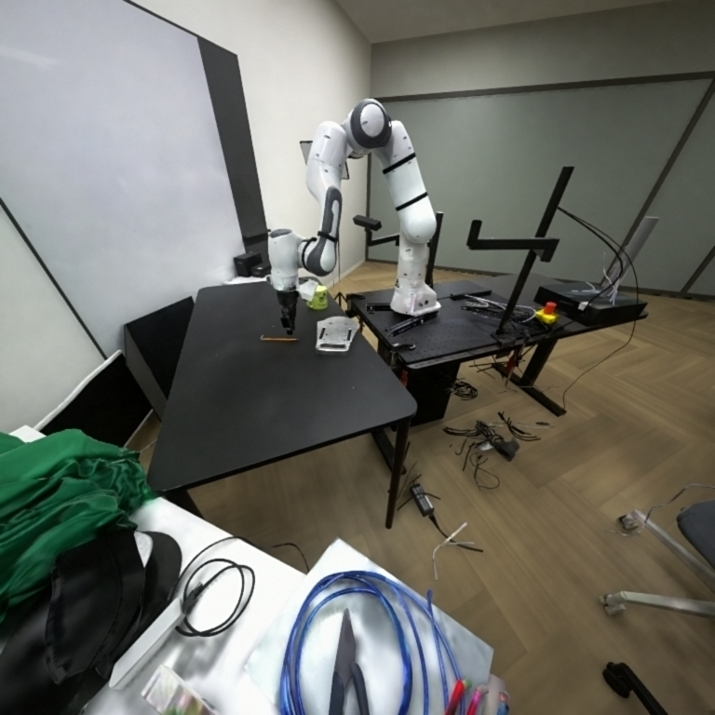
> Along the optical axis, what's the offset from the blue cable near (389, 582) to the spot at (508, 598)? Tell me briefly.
Approximately 55.1 cm.
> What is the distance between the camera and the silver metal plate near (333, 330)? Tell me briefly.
Around 108.8 cm.
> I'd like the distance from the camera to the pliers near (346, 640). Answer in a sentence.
Its depth is about 38.2 cm.
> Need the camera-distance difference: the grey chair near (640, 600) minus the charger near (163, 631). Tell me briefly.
Something like 49.9 cm.
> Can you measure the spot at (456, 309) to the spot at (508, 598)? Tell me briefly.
Close to 119.2 cm.
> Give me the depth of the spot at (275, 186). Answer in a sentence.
The camera is 226.5 cm from the spot at (275, 186).
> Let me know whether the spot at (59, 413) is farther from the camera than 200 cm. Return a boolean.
false
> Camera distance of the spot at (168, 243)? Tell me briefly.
153.8 cm or so.
